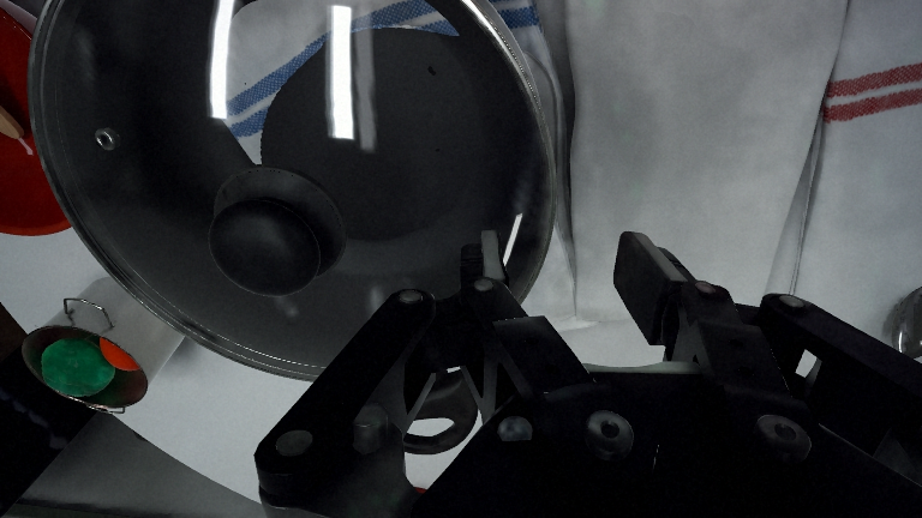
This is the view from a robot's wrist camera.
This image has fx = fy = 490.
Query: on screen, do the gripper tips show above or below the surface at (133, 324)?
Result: Above
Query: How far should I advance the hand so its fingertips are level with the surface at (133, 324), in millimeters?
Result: 166 mm
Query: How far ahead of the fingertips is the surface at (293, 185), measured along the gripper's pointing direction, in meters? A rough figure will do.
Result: 0.04 m
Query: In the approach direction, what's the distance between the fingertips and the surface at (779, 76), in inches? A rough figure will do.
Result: 6 in
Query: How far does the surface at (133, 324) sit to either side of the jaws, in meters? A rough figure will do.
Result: Left by 0.29 m
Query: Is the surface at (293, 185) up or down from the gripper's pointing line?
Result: Up
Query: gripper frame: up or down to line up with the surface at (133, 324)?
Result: Down
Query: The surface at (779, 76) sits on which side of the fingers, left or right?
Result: Right
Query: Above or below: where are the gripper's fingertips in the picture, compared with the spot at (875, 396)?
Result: Above
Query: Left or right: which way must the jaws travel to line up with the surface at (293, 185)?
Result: Left
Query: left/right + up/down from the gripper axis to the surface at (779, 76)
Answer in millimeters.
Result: Right by 152 mm, then up by 44 mm
